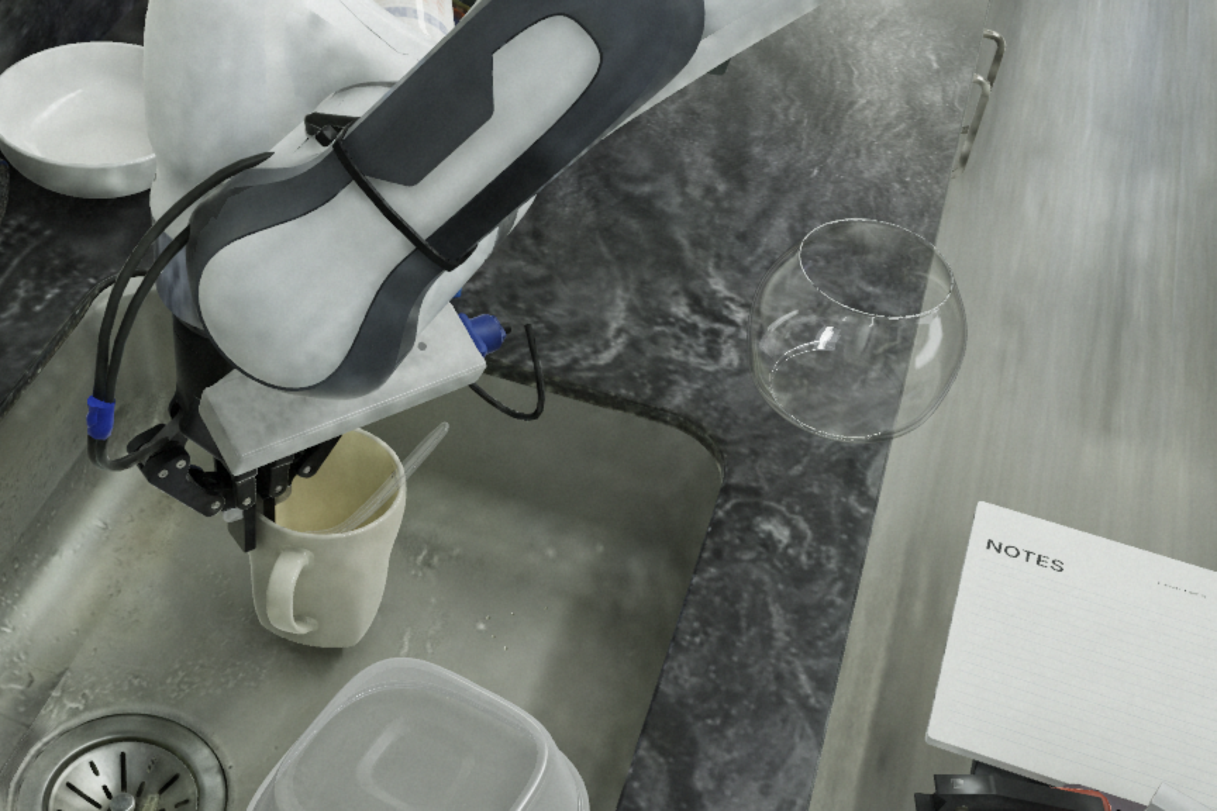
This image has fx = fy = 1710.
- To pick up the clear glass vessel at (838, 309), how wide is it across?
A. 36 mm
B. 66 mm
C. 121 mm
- C.
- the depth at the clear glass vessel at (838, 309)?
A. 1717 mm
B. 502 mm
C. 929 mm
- C.
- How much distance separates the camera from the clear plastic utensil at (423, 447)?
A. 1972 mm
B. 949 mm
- B.
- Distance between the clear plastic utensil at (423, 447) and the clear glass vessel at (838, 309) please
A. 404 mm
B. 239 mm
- B.
